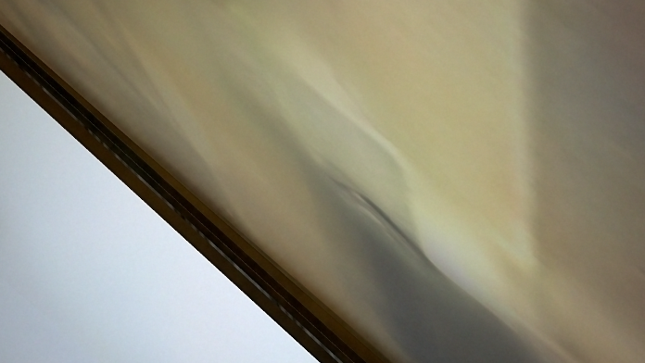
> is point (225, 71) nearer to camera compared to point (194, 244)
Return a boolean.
true
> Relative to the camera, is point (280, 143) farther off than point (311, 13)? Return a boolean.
true
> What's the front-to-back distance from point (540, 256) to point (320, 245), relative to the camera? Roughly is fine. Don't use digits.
fifty-one centimetres
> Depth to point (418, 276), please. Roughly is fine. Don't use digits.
ninety-two centimetres
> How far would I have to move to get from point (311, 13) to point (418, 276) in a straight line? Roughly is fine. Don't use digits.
thirty-five centimetres
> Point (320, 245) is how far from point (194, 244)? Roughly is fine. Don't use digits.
forty-seven centimetres
